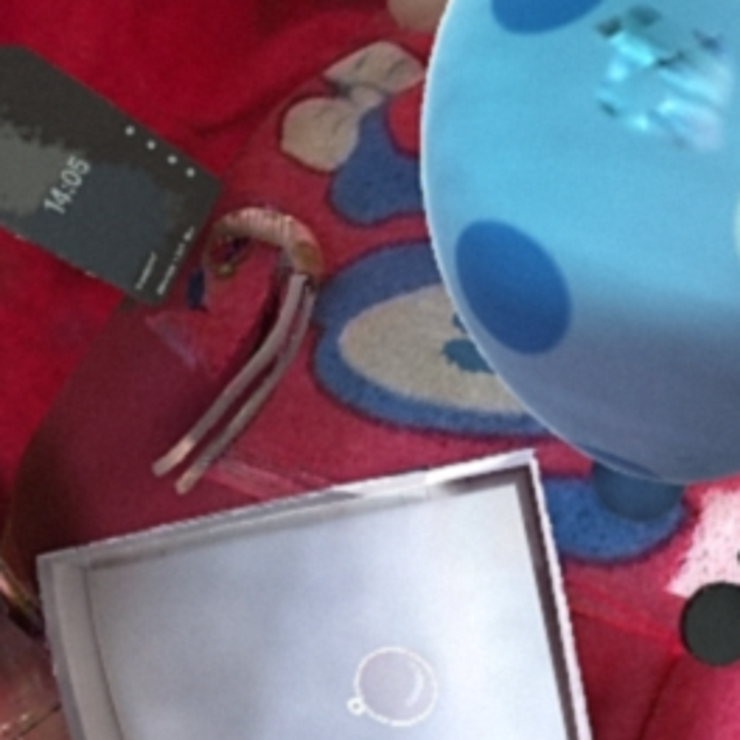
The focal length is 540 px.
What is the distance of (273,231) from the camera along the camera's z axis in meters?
0.23

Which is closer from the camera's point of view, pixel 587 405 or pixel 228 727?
pixel 587 405

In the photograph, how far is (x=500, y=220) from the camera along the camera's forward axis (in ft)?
0.21

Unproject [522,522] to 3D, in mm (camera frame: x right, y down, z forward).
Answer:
(53, 53, 179)

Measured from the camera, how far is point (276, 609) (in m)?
0.19

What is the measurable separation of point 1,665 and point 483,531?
0.24 metres

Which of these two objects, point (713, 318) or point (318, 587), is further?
point (318, 587)

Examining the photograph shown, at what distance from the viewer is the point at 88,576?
22.4cm

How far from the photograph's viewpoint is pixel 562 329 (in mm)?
66

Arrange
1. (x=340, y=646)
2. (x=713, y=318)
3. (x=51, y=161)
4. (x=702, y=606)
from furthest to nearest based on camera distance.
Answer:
(x=51, y=161) → (x=340, y=646) → (x=702, y=606) → (x=713, y=318)

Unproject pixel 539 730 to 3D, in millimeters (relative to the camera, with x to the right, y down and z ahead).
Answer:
(56, 126, 154)

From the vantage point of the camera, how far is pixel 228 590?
20.2 centimetres

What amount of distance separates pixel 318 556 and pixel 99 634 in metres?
0.12

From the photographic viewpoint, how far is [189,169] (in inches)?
9.81

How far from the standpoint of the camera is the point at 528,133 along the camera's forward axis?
0.06 meters

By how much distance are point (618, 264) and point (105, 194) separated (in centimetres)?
23.5
